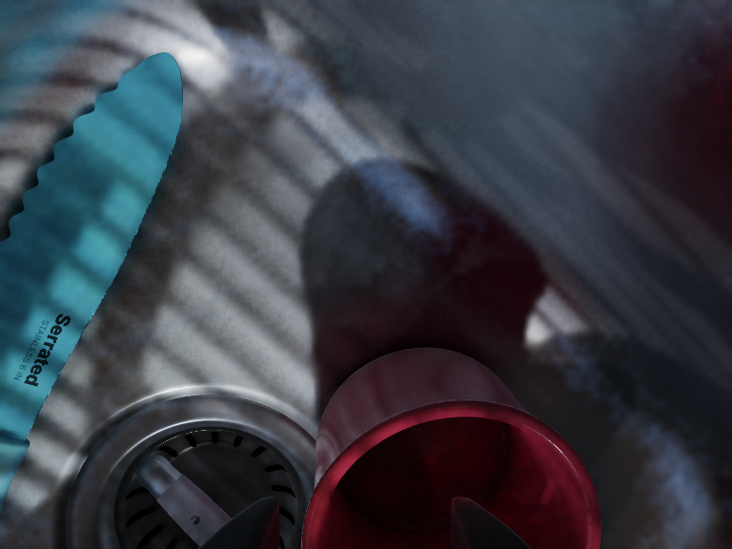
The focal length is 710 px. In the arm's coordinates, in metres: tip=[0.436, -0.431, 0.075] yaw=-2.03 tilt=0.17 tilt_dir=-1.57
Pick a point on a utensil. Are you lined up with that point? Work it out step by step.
Utensil: pixel (162, 483)
Spot straight below the gripper: (349, 467)
Offset right in the image ≈ -0.067 m
Offset up in the image ≈ -0.038 m
Image right, in the arm's axes = (cos(yaw), sin(yaw)) = (cos(-2.03), sin(-2.03)) = (-0.443, -0.896)
Image up, in the arm's axes = (-sin(yaw), cos(yaw)) = (0.896, -0.443)
Move = offset right * image right + offset up * image up = -0.067 * (-0.443, -0.896) + (-0.038) * (0.896, -0.443) = (-0.004, 0.077) m
Target = tip + move = (0.436, -0.431) + (-0.004, 0.077) = (0.432, -0.354) m
Length of the move = sqrt((-0.004)^2 + 0.077^2) = 0.077 m
Lined up (within 0.02 m)? 0.077 >= 0.02, so no
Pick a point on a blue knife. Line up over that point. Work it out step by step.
Blue knife: pixel (106, 184)
Spot straight below the gripper: (349, 467)
Offset right in the image ≈ -0.079 m
Offset up in the image ≈ 0.084 m
Image right, in the arm's axes = (cos(yaw), sin(yaw)) = (cos(-2.03), sin(-2.03)) = (-0.443, -0.896)
Image up, in the arm's axes = (-sin(yaw), cos(yaw)) = (0.896, -0.443)
Move = offset right * image right + offset up * image up = -0.079 * (-0.443, -0.896) + 0.084 * (0.896, -0.443) = (0.110, 0.034) m
Target = tip + move = (0.436, -0.431) + (0.110, 0.034) = (0.546, -0.397) m
Length of the move = sqrt(0.110^2 + 0.034^2) = 0.115 m
Already lined up (within 0.02 m)? 0.115 >= 0.02, so no
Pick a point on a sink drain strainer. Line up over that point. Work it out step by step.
Sink drain strainer: pixel (94, 505)
Spot straight below the gripper: (349, 467)
Offset right in the image ≈ -0.094 m
Offset up in the image ≈ -0.045 m
Image right, in the arm's axes = (cos(yaw), sin(yaw)) = (cos(-2.03), sin(-2.03)) = (-0.443, -0.896)
Image up, in the arm's axes = (-sin(yaw), cos(yaw)) = (0.896, -0.443)
Move = offset right * image right + offset up * image up = -0.094 * (-0.443, -0.896) + (-0.045) * (0.896, -0.443) = (0.001, 0.104) m
Target = tip + move = (0.436, -0.431) + (0.001, 0.104) = (0.437, -0.327) m
Length of the move = sqrt(0.001^2 + 0.104^2) = 0.104 m
Already lined up (within 0.02 m)? 0.104 >= 0.02, so no
